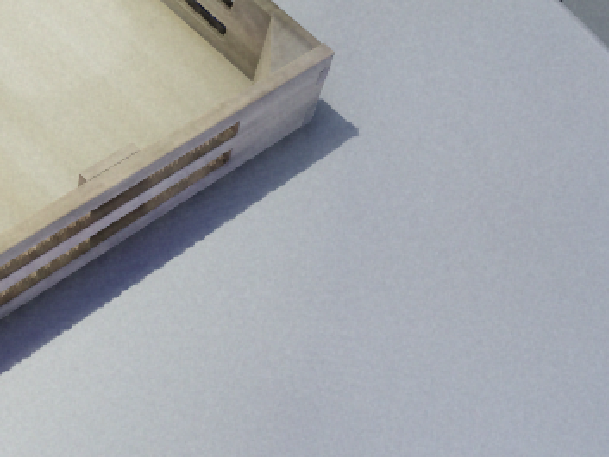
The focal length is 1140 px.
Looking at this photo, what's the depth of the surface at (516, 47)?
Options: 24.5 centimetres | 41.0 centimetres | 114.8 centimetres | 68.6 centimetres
68.6 centimetres
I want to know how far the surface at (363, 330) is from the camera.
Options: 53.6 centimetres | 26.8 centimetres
53.6 centimetres
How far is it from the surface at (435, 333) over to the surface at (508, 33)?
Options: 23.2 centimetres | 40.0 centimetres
23.2 centimetres
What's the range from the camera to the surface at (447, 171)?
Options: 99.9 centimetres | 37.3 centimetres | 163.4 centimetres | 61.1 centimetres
61.1 centimetres
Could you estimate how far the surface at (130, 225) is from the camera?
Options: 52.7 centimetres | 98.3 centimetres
52.7 centimetres
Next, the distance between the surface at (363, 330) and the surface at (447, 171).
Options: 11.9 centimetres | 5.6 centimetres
11.9 centimetres
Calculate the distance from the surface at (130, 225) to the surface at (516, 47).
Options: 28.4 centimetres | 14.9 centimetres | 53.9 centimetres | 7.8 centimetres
28.4 centimetres
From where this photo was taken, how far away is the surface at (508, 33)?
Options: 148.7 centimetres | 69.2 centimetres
69.2 centimetres
